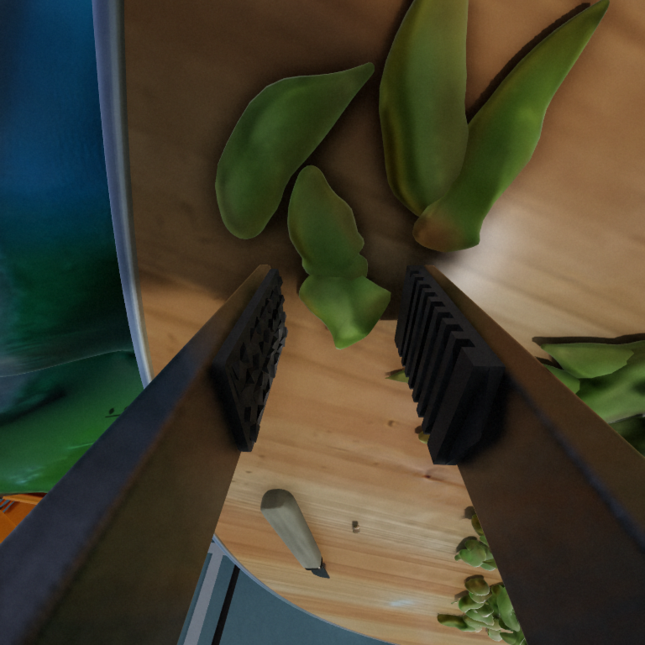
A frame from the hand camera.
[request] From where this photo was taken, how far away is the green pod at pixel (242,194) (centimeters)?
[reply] 6 cm
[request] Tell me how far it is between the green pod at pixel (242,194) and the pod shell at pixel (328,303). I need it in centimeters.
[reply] 4 cm
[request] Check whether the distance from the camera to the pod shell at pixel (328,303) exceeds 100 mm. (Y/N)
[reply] N
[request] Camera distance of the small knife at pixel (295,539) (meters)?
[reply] 0.16 m
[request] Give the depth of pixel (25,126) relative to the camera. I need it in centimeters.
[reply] 10 cm
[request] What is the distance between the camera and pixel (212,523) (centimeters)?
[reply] 4 cm
